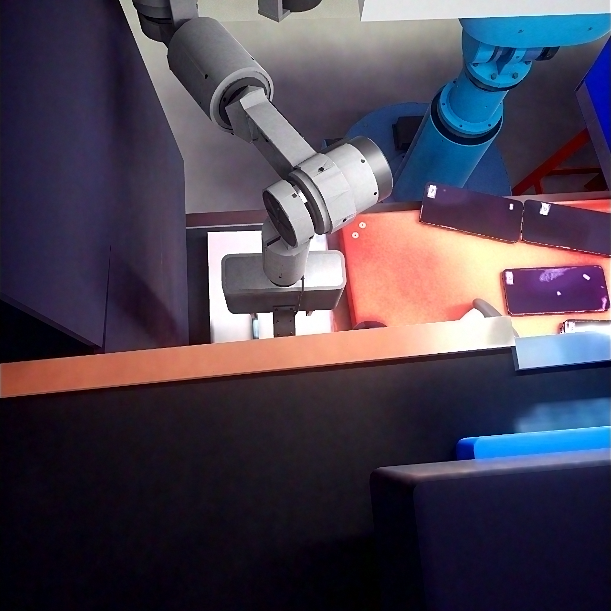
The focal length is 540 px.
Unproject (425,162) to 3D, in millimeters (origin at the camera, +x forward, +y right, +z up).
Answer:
(1273, 282, 338)

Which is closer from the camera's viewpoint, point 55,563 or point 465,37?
point 55,563

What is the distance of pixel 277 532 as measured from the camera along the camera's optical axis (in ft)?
1.543

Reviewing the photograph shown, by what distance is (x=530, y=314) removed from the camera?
886 mm

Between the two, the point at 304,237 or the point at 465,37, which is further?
the point at 465,37

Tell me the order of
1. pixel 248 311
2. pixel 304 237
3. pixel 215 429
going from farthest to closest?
pixel 248 311
pixel 215 429
pixel 304 237

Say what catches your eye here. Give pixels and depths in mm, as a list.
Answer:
- black phone (571,221): 930 mm

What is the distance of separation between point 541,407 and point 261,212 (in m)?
0.623

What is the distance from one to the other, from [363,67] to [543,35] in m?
1.240

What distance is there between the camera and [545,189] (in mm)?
1866

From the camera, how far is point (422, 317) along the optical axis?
0.887 meters

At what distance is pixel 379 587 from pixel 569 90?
2036 mm

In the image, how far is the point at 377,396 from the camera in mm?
504

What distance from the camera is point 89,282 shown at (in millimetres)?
491

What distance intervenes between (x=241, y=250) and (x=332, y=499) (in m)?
0.534

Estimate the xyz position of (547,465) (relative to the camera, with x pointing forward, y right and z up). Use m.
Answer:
(0.309, 0.139, -0.092)

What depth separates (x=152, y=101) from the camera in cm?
77.6

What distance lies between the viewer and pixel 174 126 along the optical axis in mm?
1865
